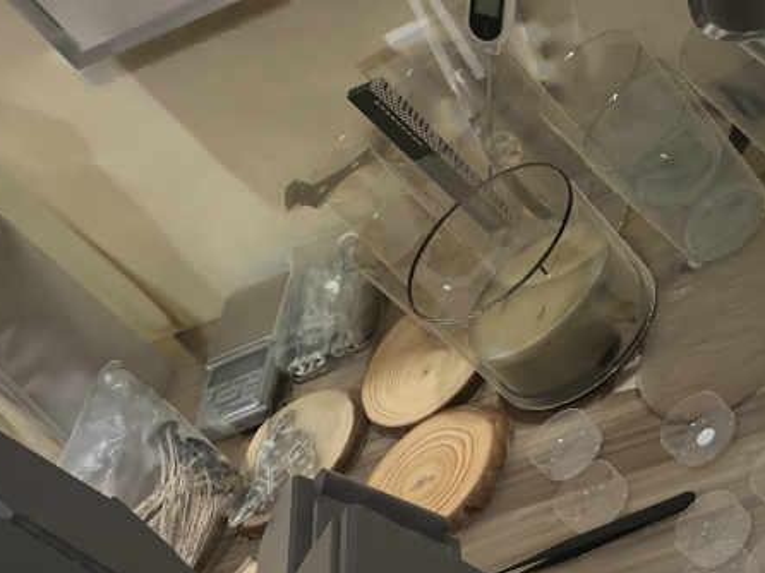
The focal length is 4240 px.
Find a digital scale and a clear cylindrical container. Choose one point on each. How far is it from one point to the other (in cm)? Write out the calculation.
Digital scale: pixel (246, 326), depth ≈ 244.7 cm
Clear cylindrical container: pixel (705, 203), depth ≈ 218.3 cm
Gap across the image ≈ 24.9 cm
Depth gap = 244.7 − 218.3 = 26.4 cm
Straight-line distance = √(gap across the image² + depth gap²) = √(24.9² + 26.4²) = 36.3 cm
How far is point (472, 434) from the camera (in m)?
2.240
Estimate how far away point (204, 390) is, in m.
2.440
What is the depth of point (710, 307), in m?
2.189
